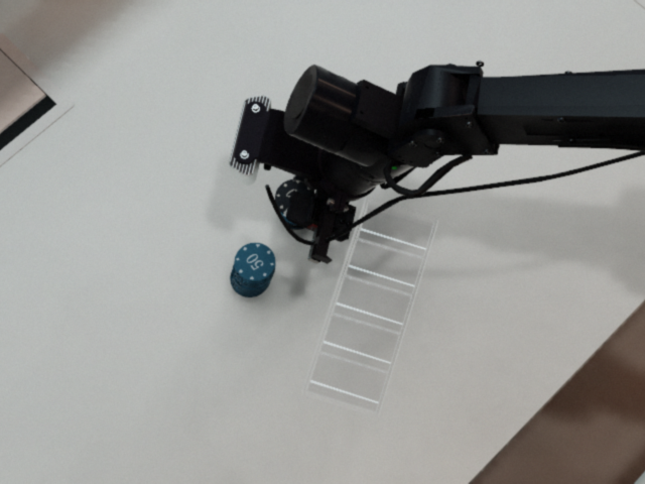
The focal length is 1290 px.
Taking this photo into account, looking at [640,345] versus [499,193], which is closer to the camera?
[499,193]

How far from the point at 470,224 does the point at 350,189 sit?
20.8 cm

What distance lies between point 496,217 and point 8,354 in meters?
0.490

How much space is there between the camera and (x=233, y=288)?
124.4 centimetres

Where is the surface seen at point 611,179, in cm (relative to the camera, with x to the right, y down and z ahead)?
(28.9, -6.2, 128.6)

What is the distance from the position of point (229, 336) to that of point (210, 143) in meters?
0.205

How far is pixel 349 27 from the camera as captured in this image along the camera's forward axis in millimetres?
1352

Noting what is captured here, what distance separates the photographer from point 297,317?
48.59 inches

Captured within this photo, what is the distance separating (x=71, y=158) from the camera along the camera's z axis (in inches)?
51.07

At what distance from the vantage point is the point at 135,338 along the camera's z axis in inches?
48.32

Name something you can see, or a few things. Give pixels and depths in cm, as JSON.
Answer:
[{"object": "clear chip box", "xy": [360, 289], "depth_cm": 123.6}, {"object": "blue chip", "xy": [248, 266], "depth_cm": 119.9}]

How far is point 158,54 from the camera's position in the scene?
4.399ft

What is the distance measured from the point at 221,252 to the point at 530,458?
0.851 meters

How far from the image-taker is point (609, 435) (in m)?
1.946

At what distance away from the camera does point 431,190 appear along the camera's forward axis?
1.283 m

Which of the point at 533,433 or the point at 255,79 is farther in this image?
the point at 533,433

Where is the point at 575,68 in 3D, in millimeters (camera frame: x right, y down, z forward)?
(263, -181, 1333)
